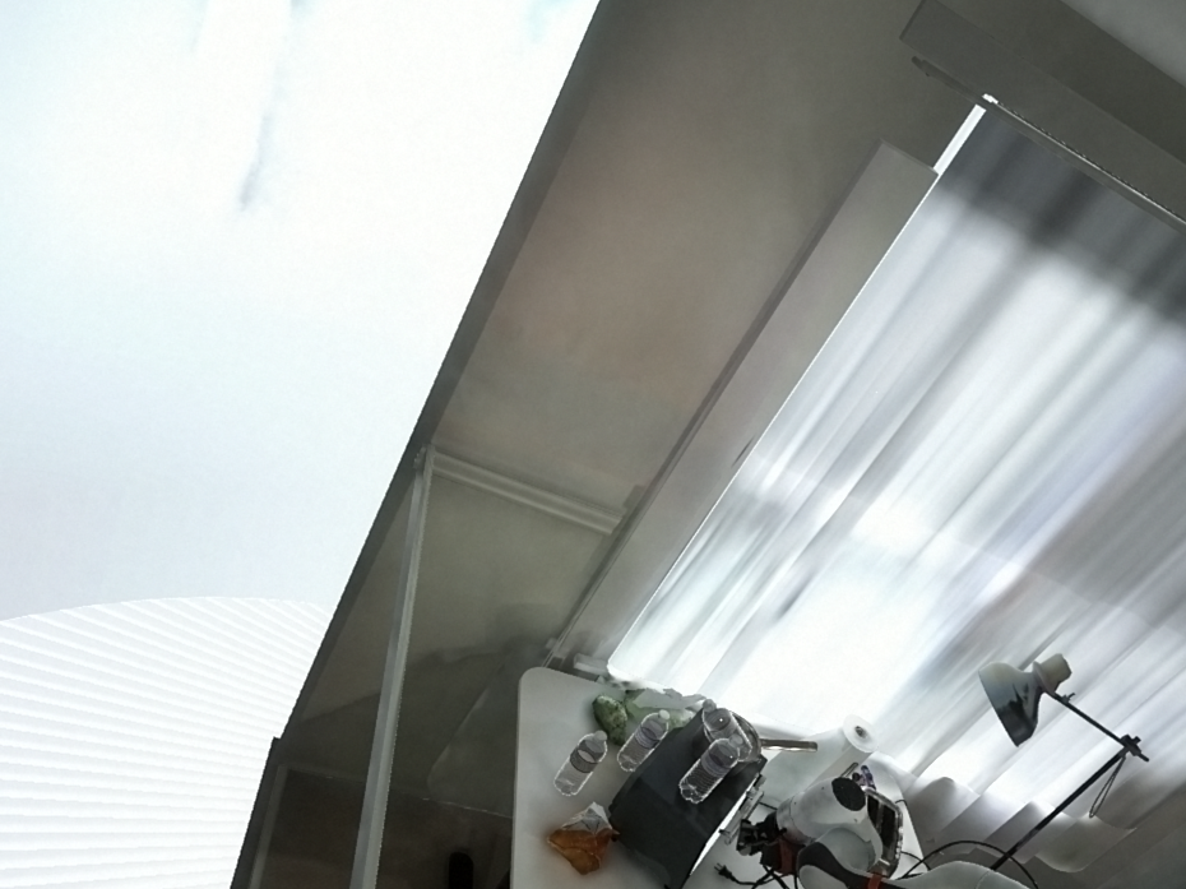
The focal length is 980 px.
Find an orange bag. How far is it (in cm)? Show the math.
Location: (584, 827)
Edge pixels: (566, 859), (609, 823)
Size in the image = sqrt((609 - 566)**2 + (859 - 823)**2) = 56 px
Real size ~ 11.8 cm
Depth = focal length * real size / size in the image = 980 * 11.8 / 56 = 206.5 cm
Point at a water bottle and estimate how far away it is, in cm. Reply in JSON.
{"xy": [721, 754], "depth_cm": 205.0}
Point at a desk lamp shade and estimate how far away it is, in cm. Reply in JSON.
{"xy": [1008, 683], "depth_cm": 236.1}
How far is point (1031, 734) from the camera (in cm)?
236.9
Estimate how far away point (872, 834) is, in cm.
179.7
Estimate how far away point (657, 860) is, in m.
2.16
